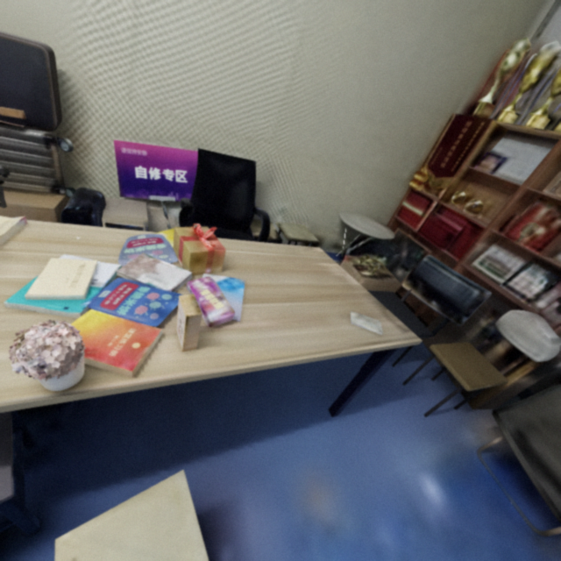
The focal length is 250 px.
distance from camera to the purple packet at (208, 304) = 896 millimeters
range to the blue rectangular packet at (145, 308) = 819 millimeters
pixel (152, 250) z distance from camera = 1100 millimeters
pixel (15, 498) range from camera = 729 millimeters
